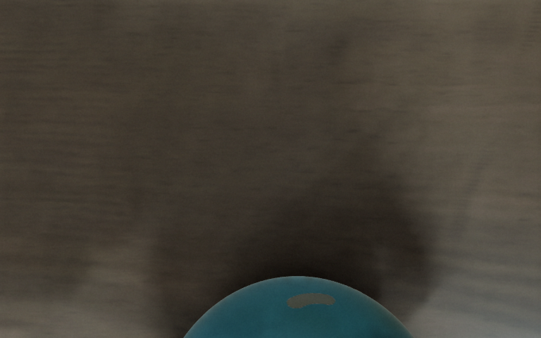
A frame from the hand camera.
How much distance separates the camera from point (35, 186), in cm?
12.5
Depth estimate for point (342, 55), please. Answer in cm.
12.5
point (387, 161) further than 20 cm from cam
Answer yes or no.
no
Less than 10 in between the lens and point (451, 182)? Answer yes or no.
yes
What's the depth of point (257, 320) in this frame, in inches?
3.1
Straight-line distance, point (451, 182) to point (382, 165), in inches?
0.8
